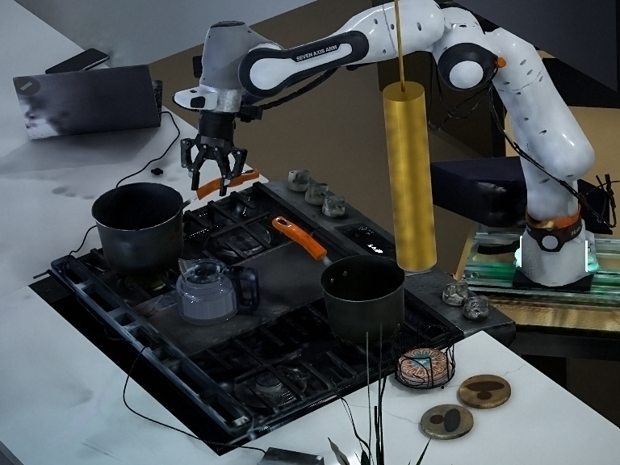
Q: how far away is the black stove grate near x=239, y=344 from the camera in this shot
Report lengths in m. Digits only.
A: 4.33
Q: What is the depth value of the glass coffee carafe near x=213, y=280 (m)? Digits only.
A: 4.36
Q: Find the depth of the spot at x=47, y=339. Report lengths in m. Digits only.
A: 4.46
